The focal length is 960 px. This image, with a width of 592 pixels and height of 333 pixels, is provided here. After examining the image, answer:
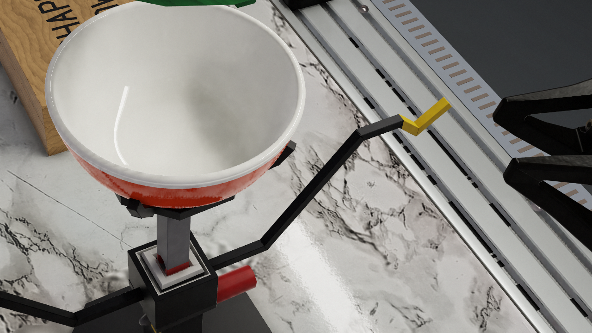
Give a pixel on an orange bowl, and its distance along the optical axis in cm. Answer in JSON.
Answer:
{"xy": [128, 70], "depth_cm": 48.6}

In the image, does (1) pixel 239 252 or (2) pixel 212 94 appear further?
(1) pixel 239 252

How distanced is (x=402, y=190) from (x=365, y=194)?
32 millimetres

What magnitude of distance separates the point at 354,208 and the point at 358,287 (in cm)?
7.6

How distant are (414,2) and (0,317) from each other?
511mm

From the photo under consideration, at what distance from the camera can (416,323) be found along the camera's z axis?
709 millimetres

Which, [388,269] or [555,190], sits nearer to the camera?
[555,190]

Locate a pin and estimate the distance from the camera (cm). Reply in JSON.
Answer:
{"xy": [228, 281], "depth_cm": 60.7}

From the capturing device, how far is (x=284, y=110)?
46.1cm

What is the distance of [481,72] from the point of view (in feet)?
2.964

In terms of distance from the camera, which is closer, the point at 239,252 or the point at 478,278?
the point at 239,252

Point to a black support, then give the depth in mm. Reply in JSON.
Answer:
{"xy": [188, 303], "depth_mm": 562}

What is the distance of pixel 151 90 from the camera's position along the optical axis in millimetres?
491

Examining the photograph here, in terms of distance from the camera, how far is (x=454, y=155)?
836mm

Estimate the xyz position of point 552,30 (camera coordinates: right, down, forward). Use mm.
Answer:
(254, -134, 950)

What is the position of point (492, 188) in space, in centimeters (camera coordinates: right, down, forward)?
(16.5, 1.8, 80.7)

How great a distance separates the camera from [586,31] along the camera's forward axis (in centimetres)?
95.3

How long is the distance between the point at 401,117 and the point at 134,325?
0.247m

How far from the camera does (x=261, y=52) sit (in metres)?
0.477

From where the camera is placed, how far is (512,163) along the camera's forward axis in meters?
0.432
